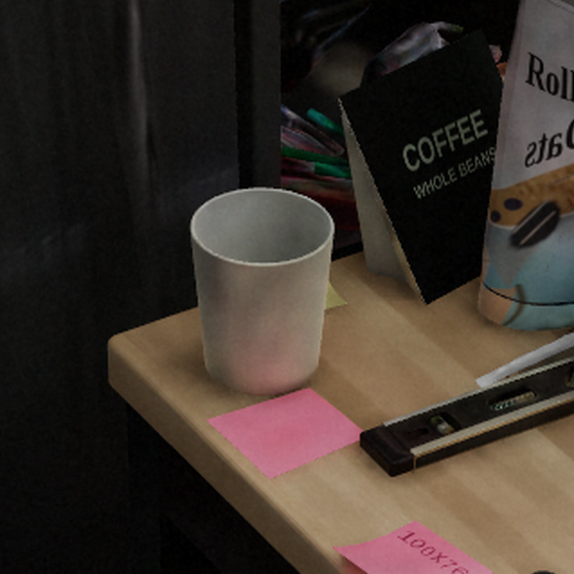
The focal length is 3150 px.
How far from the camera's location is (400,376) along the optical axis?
222.3 centimetres

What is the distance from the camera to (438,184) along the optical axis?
2.308 meters

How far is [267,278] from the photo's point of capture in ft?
7.000

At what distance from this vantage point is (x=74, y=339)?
8.487 feet

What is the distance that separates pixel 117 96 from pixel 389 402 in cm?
43.3

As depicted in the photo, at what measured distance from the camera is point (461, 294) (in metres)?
2.312

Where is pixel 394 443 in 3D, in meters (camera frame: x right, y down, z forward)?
(0.073, 0.106, 2.135)

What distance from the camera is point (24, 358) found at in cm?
255.8

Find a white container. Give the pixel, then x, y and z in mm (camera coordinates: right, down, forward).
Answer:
[254,261], at (-23, -18, 2234)

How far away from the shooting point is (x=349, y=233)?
2868mm

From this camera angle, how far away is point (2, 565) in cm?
264.5

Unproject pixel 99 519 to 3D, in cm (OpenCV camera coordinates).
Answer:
(-16.0, 19.9, 270.0)
